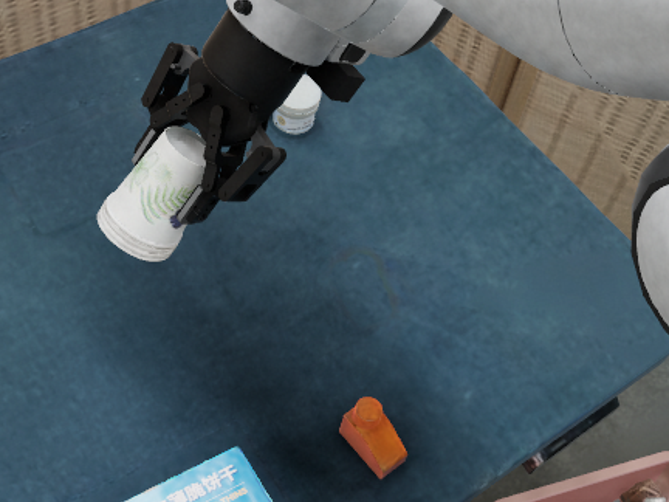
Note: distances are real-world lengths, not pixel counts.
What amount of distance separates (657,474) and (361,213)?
837mm

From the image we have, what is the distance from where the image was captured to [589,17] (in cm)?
46.4

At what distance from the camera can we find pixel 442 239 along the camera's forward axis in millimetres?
1178

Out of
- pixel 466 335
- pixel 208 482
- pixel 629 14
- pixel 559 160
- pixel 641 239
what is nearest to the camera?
pixel 641 239

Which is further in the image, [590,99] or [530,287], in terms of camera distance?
[590,99]

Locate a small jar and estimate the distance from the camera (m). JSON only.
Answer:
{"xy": [304, 120], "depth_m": 1.218}

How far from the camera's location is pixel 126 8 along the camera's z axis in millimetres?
1774

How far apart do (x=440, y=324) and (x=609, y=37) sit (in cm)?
67.8

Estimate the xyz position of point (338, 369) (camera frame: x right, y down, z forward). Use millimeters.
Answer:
(4, 117, 1071)

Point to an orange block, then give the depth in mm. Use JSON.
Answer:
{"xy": [369, 426], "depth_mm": 993}

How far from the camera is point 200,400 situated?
1033 millimetres

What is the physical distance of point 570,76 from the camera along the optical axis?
0.513 meters

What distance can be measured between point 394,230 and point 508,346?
0.180 m

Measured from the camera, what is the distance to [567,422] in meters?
1.071

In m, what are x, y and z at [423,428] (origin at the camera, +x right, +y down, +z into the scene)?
(0.087, 0.173, 1.046)

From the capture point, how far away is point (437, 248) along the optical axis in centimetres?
117.0

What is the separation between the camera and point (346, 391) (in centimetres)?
105.8

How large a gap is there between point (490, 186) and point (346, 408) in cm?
33.5

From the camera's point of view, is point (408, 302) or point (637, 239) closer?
point (637, 239)
